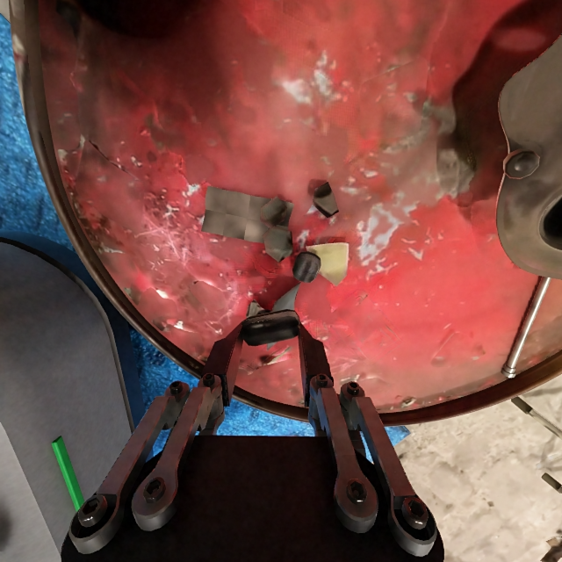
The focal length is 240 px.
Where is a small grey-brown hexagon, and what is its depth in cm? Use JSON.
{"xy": [270, 214], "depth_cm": 18.1}
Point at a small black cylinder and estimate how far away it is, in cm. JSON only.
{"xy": [269, 327], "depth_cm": 15.9}
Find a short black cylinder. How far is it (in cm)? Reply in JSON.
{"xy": [306, 265], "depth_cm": 19.0}
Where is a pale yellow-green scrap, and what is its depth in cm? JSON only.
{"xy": [335, 261], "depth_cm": 20.2}
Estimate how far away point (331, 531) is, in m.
0.061
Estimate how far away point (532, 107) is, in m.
0.118
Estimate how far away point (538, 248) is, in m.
0.141
